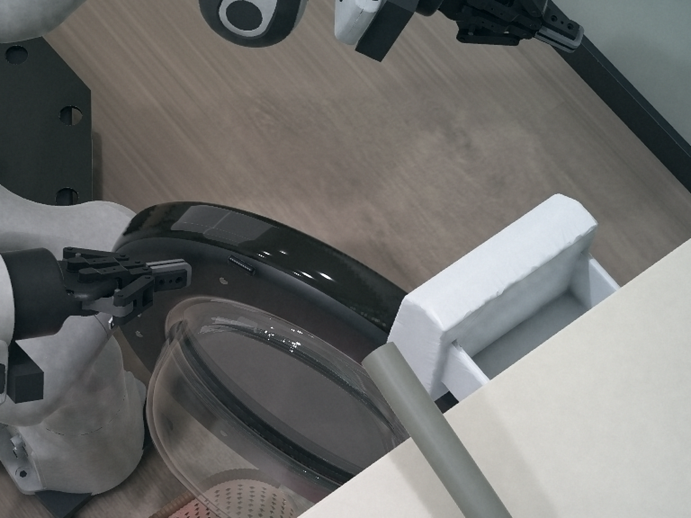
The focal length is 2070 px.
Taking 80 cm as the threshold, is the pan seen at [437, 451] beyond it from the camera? yes
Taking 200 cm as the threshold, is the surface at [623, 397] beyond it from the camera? no
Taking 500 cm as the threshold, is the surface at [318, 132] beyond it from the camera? no
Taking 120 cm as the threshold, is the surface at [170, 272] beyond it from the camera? yes
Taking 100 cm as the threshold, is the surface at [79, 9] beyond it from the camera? yes
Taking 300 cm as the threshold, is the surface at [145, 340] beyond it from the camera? no
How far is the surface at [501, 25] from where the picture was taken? 179 cm or so.
